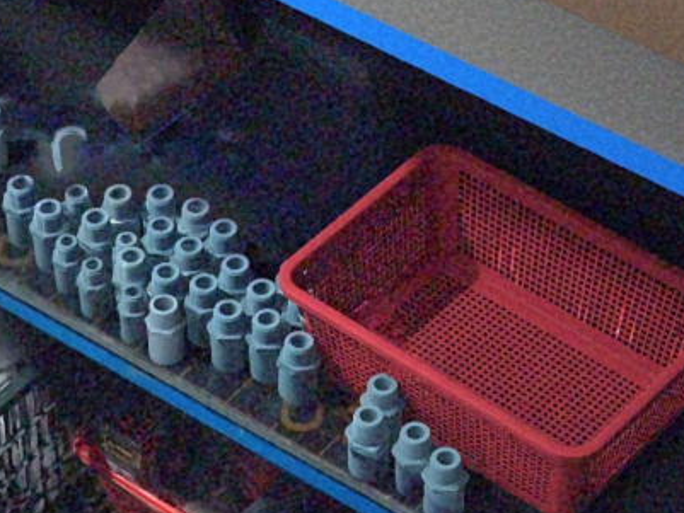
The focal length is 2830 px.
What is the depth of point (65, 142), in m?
2.675
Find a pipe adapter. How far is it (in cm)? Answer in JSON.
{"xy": [376, 437], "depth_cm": 234.5}
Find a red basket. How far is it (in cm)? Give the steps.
Position in the image: (657, 389)
Endpoints: (335, 219), (670, 425)
Apparent size = √((670 - 335)² + (425 - 219)²) = 393 px
Actual size ≈ 33.5 cm
Depth = focal length × actual size / apparent size = 2830 × 33.5 / 393 = 241.2 cm
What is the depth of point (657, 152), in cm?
190.0
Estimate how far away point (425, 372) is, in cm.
230.5
